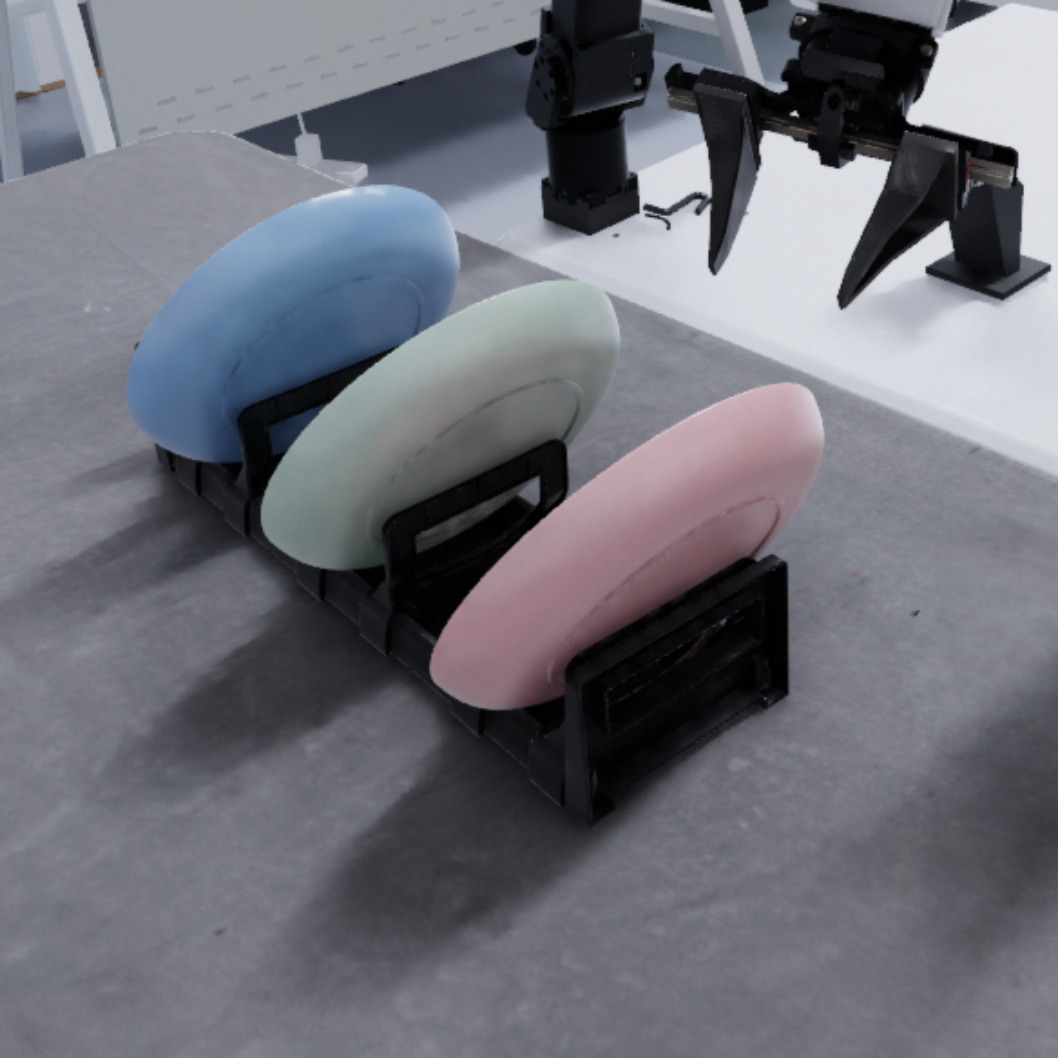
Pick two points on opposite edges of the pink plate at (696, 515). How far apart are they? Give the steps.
Physical span ~ 18.5 cm
Opposite edges: (438, 686), (820, 414)
Apparent span = sqrt((820 - 438)**2 + (686 - 414)**2) = 469 px
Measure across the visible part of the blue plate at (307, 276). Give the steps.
Physical span ~ 19.0 cm
Opposite edges: (134, 423), (441, 207)
Apparent span = sqrt((441 - 134)**2 + (423 - 207)**2) = 375 px
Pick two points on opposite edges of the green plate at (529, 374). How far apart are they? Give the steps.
Physical span ~ 18.7 cm
Opposite edges: (265, 534), (615, 314)
Apparent span = sqrt((615 - 265)**2 + (534 - 314)**2) = 413 px
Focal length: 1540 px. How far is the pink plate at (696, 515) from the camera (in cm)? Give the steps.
Distance = focal length * physical span / apparent span = 1540 * 18.5 / 469 = 60.7 cm
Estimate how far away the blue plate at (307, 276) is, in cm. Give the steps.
Distance = focal length * physical span / apparent span = 1540 * 19.0 / 375 = 78.0 cm
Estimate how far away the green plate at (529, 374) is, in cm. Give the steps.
Distance = focal length * physical span / apparent span = 1540 * 18.7 / 413 = 69.7 cm
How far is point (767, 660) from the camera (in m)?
0.710
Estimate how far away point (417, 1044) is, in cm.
55.3
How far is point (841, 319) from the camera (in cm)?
103.1
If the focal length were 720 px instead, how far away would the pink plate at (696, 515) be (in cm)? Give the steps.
Distance = focal length * physical span / apparent span = 720 * 18.5 / 469 = 28.4 cm
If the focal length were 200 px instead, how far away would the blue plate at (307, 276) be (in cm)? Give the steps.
Distance = focal length * physical span / apparent span = 200 * 19.0 / 375 = 10.1 cm
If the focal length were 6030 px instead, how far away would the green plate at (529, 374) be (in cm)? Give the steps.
Distance = focal length * physical span / apparent span = 6030 * 18.7 / 413 = 273.0 cm
